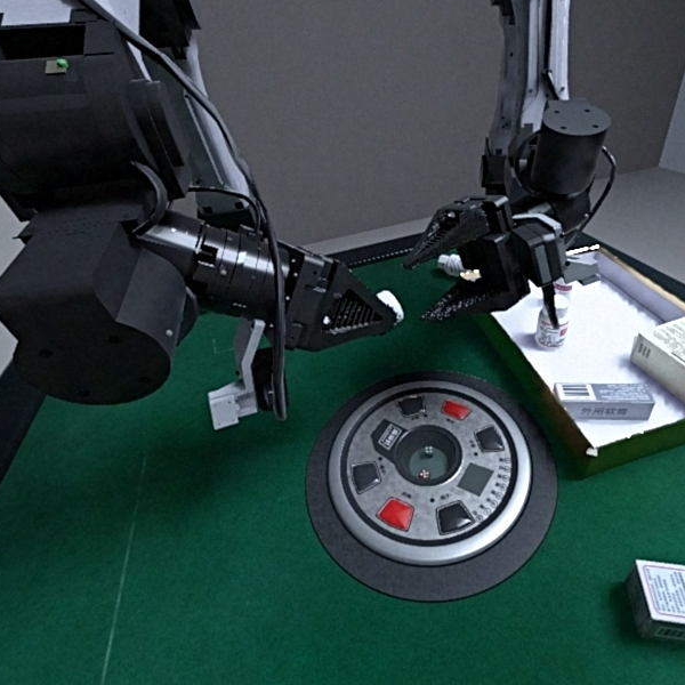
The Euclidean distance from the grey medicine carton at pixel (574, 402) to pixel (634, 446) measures 2.4 inches.
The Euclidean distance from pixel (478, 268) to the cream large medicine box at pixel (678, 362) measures 8.8 inches.
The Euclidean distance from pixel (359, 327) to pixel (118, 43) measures 8.4 inches.
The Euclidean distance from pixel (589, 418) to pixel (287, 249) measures 13.0 inches.
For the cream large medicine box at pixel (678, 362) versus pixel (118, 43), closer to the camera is pixel (118, 43).
